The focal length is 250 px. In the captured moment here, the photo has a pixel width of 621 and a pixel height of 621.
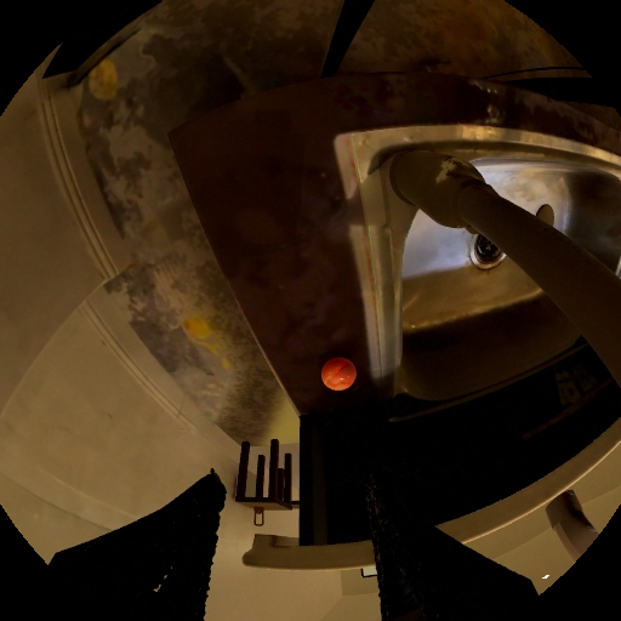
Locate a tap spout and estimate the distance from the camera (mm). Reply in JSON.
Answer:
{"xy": [449, 180], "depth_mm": 108}

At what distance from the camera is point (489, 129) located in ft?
0.446

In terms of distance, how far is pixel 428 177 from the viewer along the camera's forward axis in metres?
0.118

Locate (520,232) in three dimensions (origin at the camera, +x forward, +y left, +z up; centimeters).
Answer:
(6.4, -7.5, 2.8)

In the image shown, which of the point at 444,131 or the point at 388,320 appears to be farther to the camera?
the point at 388,320

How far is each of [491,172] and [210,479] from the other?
0.504 meters

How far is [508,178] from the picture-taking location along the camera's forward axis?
0.307m

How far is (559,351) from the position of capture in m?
0.344

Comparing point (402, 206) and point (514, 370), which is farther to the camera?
point (514, 370)

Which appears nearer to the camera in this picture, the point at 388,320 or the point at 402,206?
the point at 402,206

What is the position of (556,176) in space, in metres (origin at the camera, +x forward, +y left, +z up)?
(0.280, -0.495, 0.270)

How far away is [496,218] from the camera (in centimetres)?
7.7

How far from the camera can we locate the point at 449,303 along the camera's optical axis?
47.4 cm

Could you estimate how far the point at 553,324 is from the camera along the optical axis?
0.396m

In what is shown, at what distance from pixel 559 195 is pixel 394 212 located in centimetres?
50.5

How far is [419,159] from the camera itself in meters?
0.135

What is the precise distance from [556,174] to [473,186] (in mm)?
486

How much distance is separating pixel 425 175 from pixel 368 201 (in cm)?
6.7

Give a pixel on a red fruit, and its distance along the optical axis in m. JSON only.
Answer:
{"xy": [332, 372], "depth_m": 0.268}
